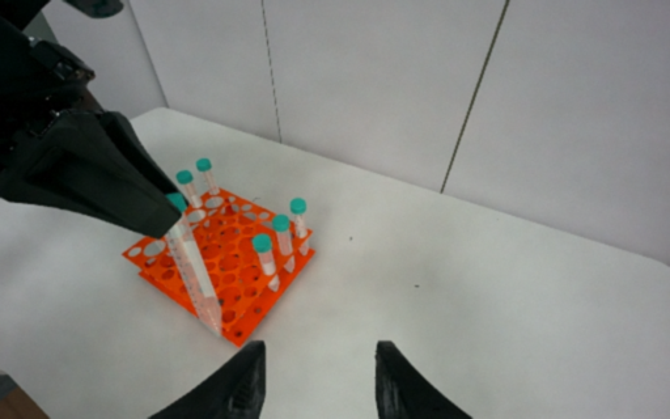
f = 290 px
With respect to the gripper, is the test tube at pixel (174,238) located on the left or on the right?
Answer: Left.
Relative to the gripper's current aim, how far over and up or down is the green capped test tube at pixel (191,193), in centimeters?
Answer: 21.5 cm to the left, 4.8 cm up.
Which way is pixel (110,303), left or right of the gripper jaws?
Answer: Left.
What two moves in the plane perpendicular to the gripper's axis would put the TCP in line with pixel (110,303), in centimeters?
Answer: 31.4 cm to the left, 10.6 cm down.
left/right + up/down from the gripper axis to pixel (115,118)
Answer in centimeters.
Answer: 13.0 cm to the left, 10.7 cm up.
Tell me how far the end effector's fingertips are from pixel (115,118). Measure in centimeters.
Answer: 18.6 cm.
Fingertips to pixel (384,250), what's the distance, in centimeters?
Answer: 36.9 cm.
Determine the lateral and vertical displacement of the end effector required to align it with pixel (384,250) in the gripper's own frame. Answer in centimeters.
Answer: 8.6 cm to the right, 4.7 cm down.
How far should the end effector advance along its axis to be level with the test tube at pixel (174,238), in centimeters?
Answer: 8.2 cm.
